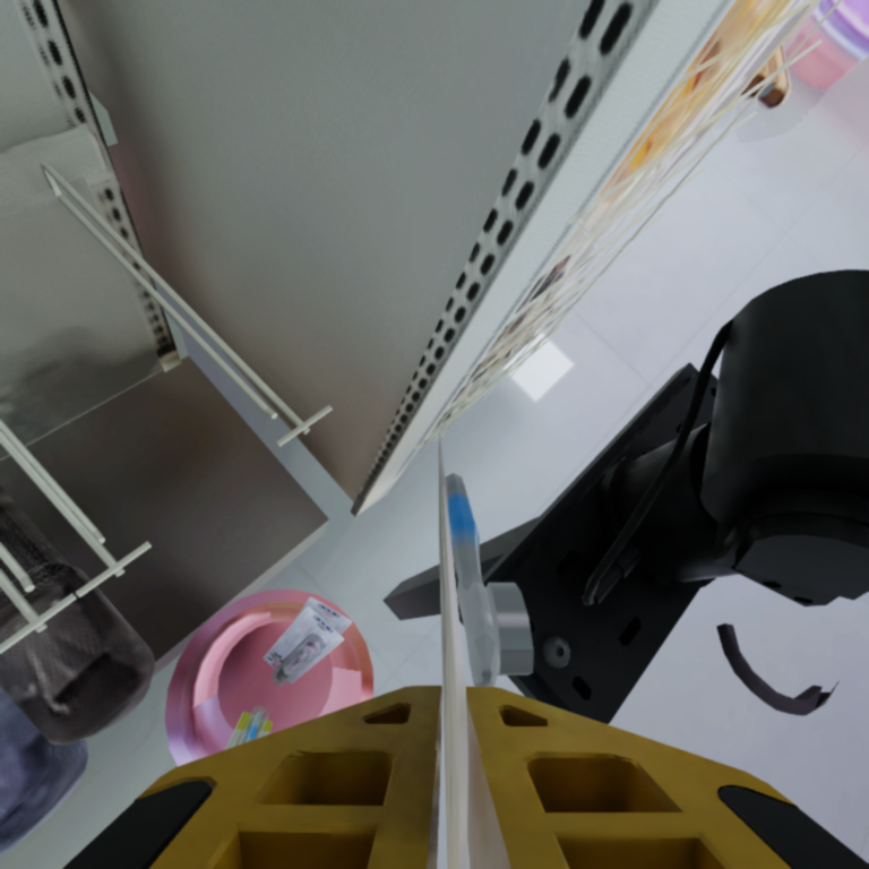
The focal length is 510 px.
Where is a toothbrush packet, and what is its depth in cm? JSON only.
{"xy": [507, 630], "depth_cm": 8.6}
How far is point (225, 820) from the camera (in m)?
0.04
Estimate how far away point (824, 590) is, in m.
0.15
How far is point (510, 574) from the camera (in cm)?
22.9
